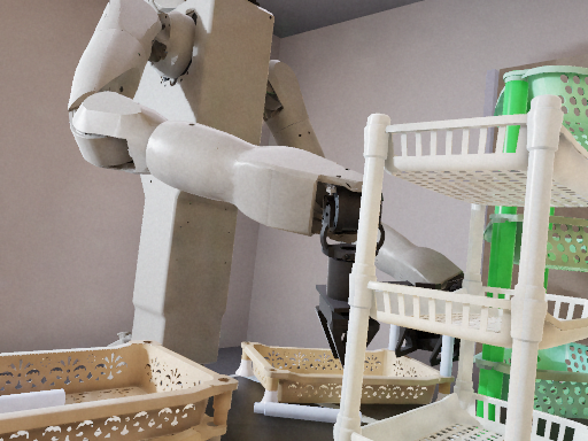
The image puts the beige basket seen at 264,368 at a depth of 0.718 metres.
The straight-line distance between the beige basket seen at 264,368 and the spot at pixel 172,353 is 0.179 metres.
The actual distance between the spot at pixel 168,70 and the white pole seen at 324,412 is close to 0.854 metres.
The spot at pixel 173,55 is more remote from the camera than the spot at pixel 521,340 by 0.766 metres.
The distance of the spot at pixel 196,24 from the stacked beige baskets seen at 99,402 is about 0.949 metres.
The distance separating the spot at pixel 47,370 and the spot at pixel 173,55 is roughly 0.801 metres.
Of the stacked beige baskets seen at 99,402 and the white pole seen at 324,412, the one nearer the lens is the stacked beige baskets.
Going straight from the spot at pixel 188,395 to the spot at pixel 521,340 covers 0.295 metres.
